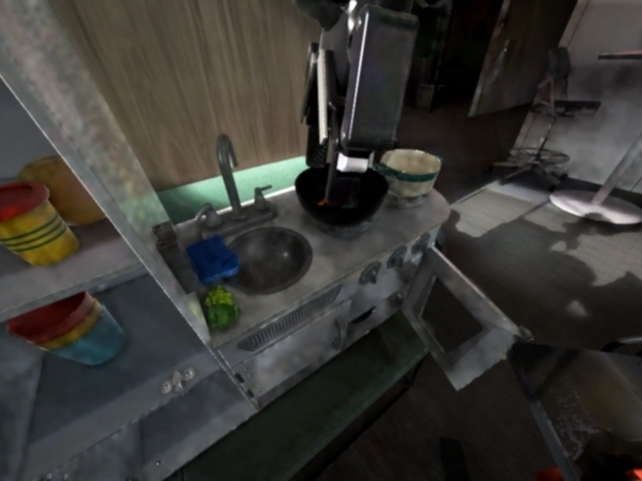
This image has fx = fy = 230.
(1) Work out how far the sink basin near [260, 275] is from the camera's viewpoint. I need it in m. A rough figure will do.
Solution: roughly 0.46 m
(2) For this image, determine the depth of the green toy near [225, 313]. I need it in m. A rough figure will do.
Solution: roughly 0.30 m
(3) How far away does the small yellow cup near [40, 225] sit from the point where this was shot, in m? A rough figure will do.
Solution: roughly 0.17 m
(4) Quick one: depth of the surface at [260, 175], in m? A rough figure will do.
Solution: roughly 0.85 m
